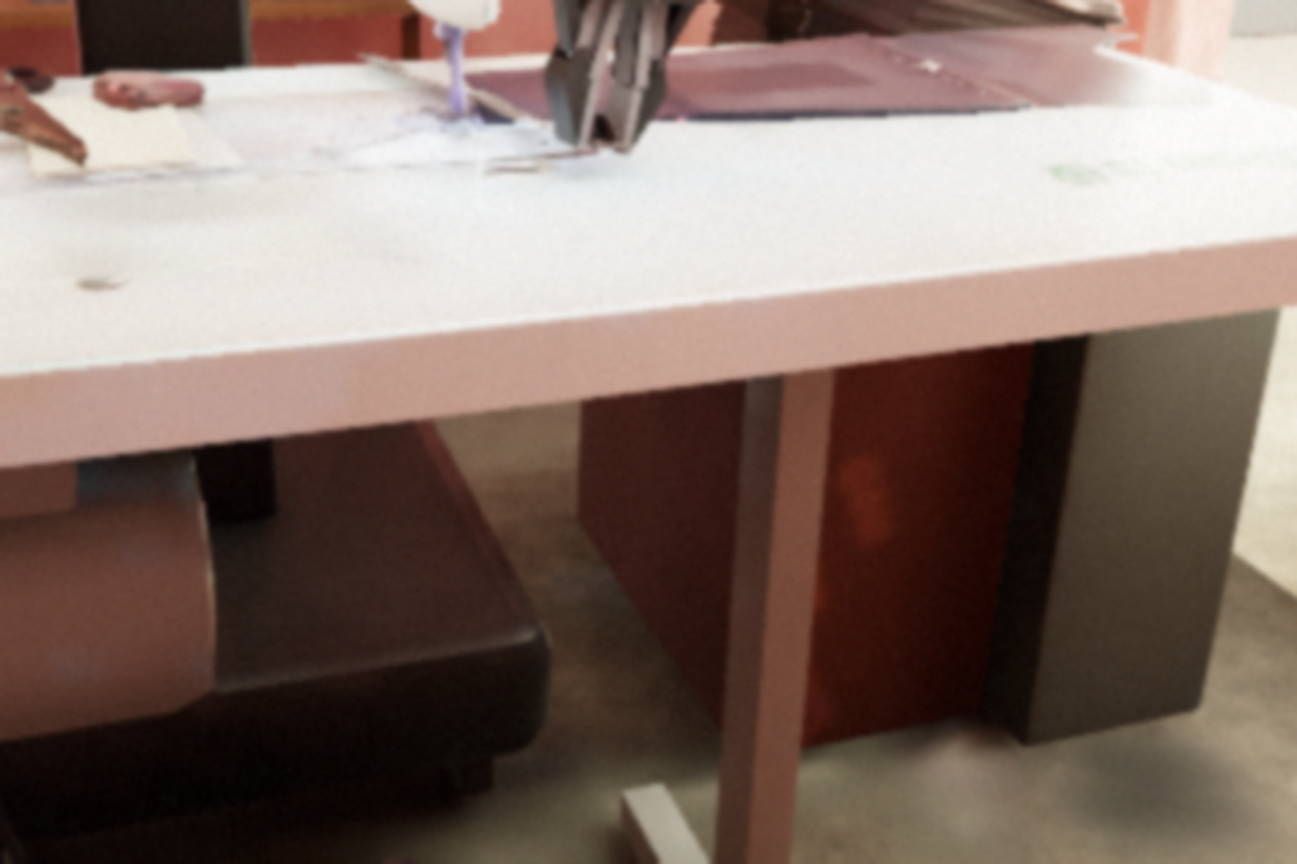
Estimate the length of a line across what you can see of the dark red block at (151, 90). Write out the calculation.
Real size ≈ 6.7 cm
Edges: (94, 90), (204, 90)
Size in the image = 204 - 94 = 110 px
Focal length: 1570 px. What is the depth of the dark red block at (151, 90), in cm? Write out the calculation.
Distance from the camera = focal length × real size / size in the image = 1570 × 6.7 / 110 = 95.6 cm
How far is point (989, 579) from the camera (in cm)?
160.1
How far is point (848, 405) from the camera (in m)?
1.46
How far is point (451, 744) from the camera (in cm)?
141.3
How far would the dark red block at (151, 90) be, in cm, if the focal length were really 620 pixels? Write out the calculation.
Distance from the camera = focal length × real size / size in the image = 620 × 6.7 / 110 = 37.8 cm
